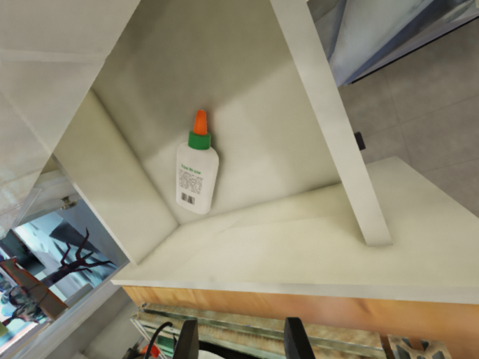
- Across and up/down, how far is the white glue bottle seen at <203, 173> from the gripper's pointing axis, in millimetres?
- The alignment correction needed for the white glue bottle seen at <203, 173> in the gripper's own frame is 43 mm to the left and 59 mm up.
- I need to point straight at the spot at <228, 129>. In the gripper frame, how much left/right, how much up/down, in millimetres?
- The in-plane displacement from the gripper axis to the spot at <228, 129> amounts to 11 mm to the left and 114 mm up.
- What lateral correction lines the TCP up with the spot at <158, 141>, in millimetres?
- The left/right gap between the gripper fingers and the spot at <158, 141> measures 121 mm to the left.
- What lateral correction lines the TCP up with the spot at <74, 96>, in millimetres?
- The left/right gap between the gripper fingers and the spot at <74, 96> measures 92 mm to the left.
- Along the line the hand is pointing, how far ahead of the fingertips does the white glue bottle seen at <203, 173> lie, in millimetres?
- The axial distance from the jaws to the white glue bottle seen at <203, 173> is 151 mm.
